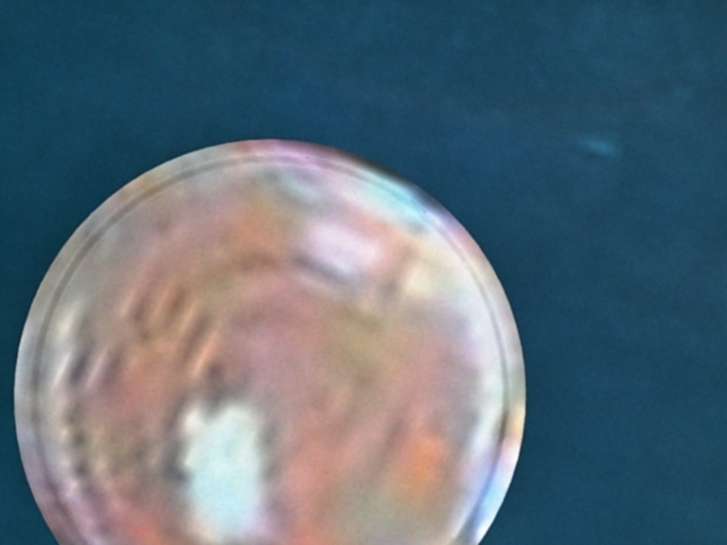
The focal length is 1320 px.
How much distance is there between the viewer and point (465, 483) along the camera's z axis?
22.8 cm

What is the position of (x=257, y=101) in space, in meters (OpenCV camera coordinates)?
(-0.025, -0.040, 0.306)

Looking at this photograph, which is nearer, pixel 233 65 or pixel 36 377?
pixel 36 377

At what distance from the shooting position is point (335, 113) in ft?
1.002

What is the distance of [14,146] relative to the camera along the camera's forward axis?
30.7 cm

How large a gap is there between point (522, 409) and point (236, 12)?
0.130 metres

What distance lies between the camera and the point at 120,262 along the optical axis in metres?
0.234

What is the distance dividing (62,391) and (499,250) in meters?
0.112

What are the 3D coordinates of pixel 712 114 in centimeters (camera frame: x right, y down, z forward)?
(8.0, -3.6, 30.3)

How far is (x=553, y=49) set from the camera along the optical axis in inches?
12.03

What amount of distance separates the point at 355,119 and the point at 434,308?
86 mm

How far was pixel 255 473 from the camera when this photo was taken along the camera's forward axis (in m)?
0.229

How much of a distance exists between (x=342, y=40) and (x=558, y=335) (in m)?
0.084

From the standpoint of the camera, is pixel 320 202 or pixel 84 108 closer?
pixel 320 202

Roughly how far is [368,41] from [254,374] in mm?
106

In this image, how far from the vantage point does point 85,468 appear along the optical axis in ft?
0.755

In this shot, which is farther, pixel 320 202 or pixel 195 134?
pixel 195 134

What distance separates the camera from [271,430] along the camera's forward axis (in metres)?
0.230

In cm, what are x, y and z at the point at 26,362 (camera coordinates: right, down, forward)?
(-5.9, 1.6, 23.1)

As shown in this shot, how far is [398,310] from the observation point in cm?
23.2
